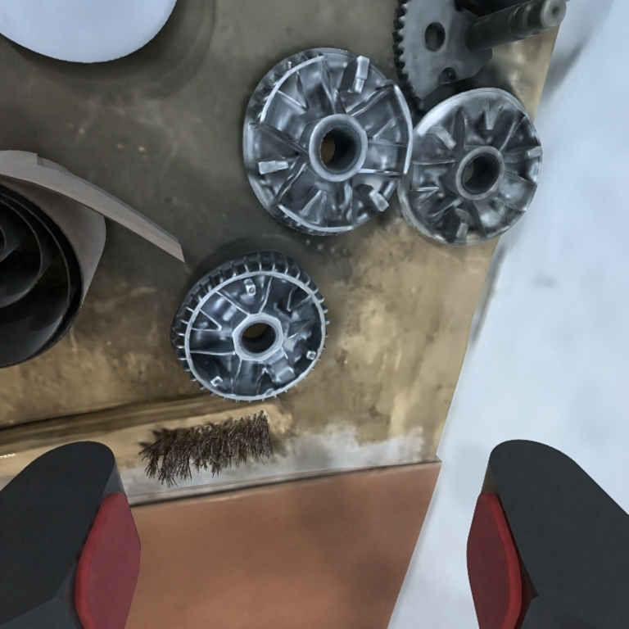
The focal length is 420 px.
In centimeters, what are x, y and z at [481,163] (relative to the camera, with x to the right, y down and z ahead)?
(12.0, -10.9, 30.3)

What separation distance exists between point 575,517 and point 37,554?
0.413 feet

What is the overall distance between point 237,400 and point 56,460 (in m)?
0.179

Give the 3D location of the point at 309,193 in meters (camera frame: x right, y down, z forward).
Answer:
(-0.003, -0.076, 0.267)

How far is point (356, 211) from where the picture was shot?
0.285 m

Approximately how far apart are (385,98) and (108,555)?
25.8 centimetres

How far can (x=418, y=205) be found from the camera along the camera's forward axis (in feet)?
0.971

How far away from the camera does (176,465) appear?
27.9 centimetres

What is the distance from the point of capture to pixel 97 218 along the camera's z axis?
0.224 m

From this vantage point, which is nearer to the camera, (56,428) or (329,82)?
(329,82)

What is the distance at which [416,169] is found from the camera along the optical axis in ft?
0.948

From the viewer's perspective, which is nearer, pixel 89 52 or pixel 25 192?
pixel 25 192

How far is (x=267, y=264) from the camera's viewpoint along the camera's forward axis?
27.3 cm

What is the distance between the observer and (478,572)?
0.377ft

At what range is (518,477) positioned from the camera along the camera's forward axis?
0.113 meters

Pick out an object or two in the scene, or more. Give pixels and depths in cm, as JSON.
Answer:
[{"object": "brown sandpaper roll", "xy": [41, 319], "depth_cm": 20.8}, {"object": "silver variator", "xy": [497, 118], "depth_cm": 28.9}, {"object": "grey kick starter gear", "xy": [460, 31], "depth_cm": 26.7}, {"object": "wooden brush", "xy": [154, 437], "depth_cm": 28.9}]

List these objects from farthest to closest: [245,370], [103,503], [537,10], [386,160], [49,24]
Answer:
[245,370] → [386,160] → [537,10] → [49,24] → [103,503]

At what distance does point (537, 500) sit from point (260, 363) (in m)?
0.220
